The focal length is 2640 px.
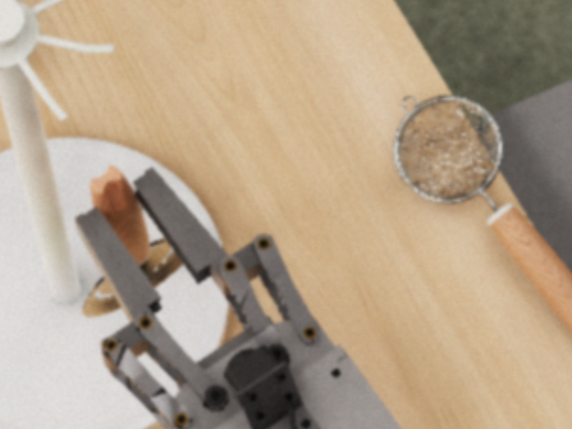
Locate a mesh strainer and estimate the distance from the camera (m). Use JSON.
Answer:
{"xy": [563, 285], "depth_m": 1.666}

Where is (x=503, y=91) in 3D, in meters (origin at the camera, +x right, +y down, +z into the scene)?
(0.201, -0.114, 2.449)

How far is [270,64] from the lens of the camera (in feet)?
5.714

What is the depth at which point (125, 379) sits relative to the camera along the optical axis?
1.271m

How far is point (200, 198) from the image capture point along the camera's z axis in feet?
5.613

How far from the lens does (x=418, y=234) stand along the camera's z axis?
1.702 m

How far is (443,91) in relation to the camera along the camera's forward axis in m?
1.735

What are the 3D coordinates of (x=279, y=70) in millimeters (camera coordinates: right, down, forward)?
(-4, -95, 1740)

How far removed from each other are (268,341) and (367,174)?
48.1 centimetres

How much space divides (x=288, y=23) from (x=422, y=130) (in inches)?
4.56

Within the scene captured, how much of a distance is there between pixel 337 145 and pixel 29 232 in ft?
0.684

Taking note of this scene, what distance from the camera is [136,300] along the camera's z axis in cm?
125.6

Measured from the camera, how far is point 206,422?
1239mm

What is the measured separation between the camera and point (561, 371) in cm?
167.1

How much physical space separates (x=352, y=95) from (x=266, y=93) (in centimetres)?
5.7
